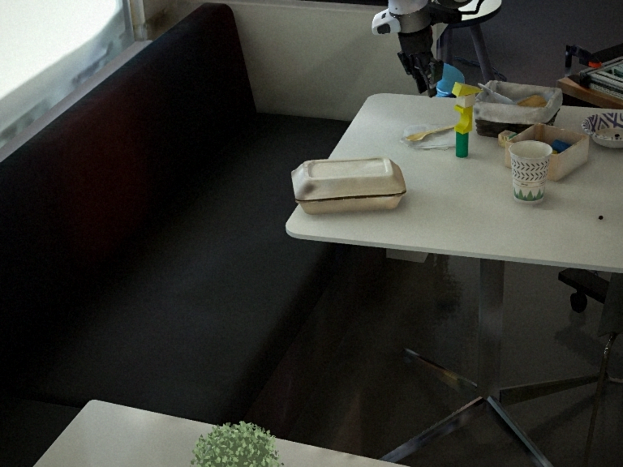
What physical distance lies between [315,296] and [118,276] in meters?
0.471

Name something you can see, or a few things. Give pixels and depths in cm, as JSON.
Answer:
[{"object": "yellow arch block", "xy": [466, 119], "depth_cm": 265.4}, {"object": "white patterned coffee cup", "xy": [525, 177], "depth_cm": 243.7}, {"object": "beige takeout container", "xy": [353, 177], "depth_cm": 244.6}]

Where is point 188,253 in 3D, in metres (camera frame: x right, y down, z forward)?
(-0.298, 0.048, 2.883)

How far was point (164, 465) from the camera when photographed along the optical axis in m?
1.788

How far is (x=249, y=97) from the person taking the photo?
3.587 meters

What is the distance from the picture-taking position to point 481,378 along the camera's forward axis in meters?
2.890

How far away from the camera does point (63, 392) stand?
7.891ft

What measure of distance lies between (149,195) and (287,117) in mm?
710

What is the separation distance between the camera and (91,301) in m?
2.710

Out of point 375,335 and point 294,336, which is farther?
point 375,335

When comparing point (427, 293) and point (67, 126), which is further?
point (427, 293)

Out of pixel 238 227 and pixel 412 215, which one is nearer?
pixel 412 215

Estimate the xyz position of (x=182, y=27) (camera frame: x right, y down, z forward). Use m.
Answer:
(-0.358, -0.574, 3.304)

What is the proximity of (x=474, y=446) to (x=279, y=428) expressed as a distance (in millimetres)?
485

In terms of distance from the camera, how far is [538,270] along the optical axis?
363.3cm

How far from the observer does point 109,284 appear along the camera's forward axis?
277.2 cm

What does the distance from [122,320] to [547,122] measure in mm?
1061

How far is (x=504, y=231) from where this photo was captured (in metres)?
2.379
